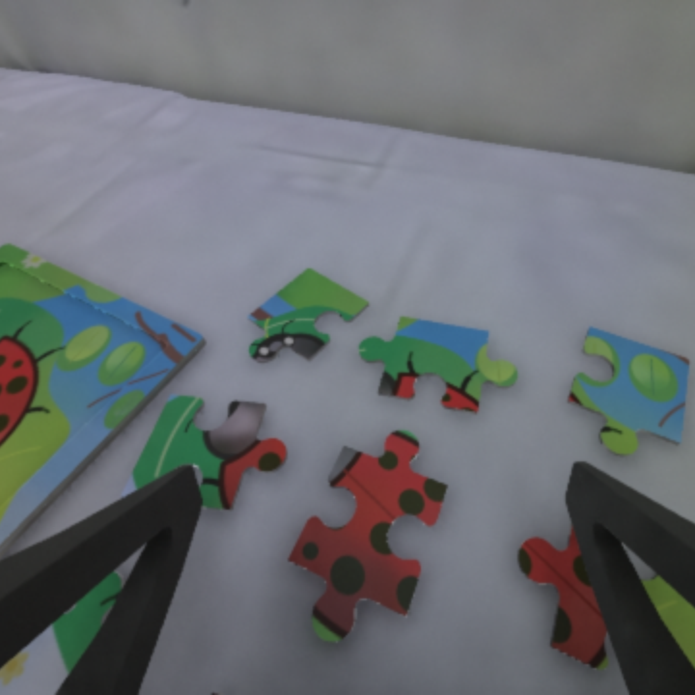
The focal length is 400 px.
the spot at (22, 495) target offset from the gripper tips (metres; use signs: + is left and up and forward):
[+0.13, -0.03, +0.02]
the spot at (219, 39) target offset from the gripper tips (metres; use signs: + is left and up and forward):
[+0.12, +0.15, +0.28]
